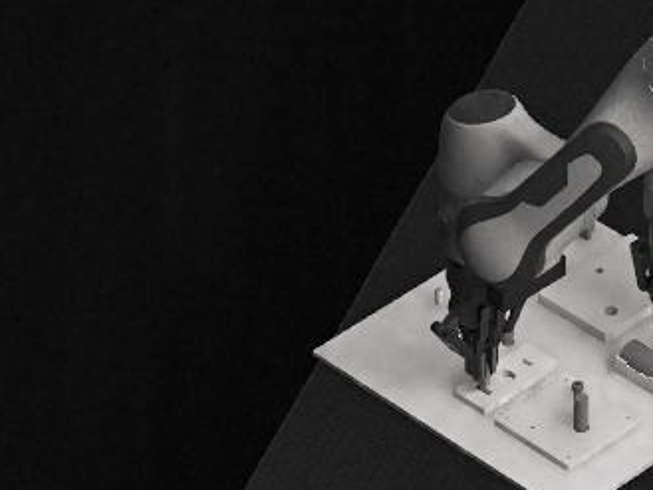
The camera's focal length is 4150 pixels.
What depth does the camera see the thick grey cylinder seen at (652, 364) at? A rough figure will do. Answer in a sentence. I'd say 4.4 m.
please estimate depth for pixel (618, 252)
A rough figure will do. Tell me briefly. About 4.6 m.
What's the depth of pixel (409, 254) in this frame? A rough figure will do. Answer in a sentence. That's 4.6 m.
